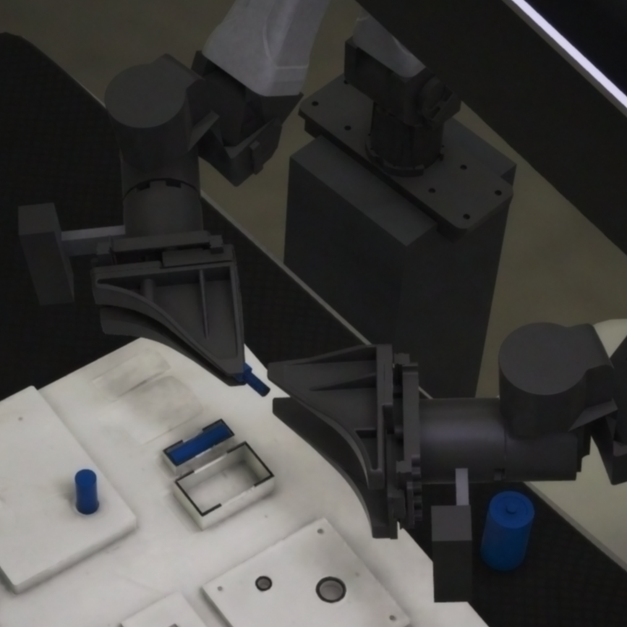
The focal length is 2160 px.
How far away does the large blue cylinder at (516,513) sit from the point where this was shot (metres)?
roughly 1.58 m
Estimate how far the blue peg at (88,479) lies from the large blue cylinder at (516,513) in the physical scene. Use metres.
roughly 0.31 m
Out of the blue peg at (88,479) and the light fixture at (520,87), which is closer in?
the light fixture
If I'm looking through this camera, how far away is the point at (69,26) (metres)?
roughly 3.03 m
